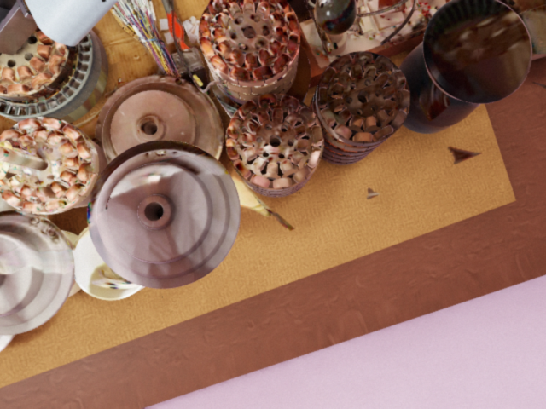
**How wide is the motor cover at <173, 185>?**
About 16.8 centimeters.

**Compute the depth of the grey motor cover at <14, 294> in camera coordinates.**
About 37.7 centimeters.

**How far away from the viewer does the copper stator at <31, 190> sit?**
About 40.4 centimeters.

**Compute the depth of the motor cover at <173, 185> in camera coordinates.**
About 35.9 centimeters.

